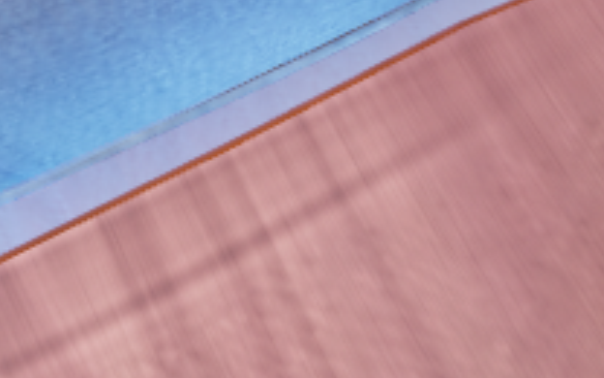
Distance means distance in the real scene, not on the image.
Measured point to point, the point at [172, 274] and the point at [558, 79] are 9.7 cm apart.
A string stretched from the point at [439, 97] to the point at [286, 332] would measure 6.3 cm.
The photo places the point at [439, 97] at a depth of 19.5 cm.
From the lens, the point at [219, 187] is about 18.6 cm away.
